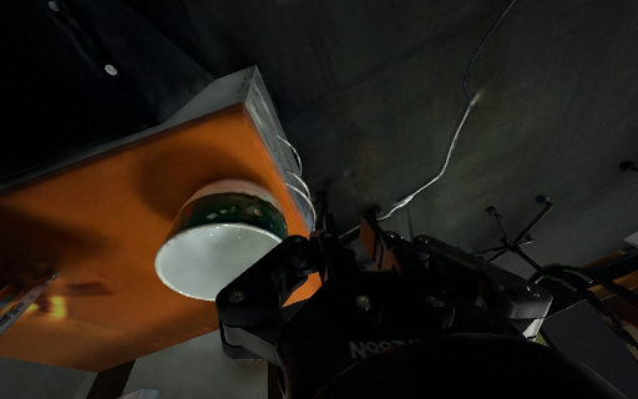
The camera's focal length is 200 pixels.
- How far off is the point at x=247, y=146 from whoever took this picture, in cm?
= 21.5
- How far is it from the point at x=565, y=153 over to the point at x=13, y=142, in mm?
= 2125
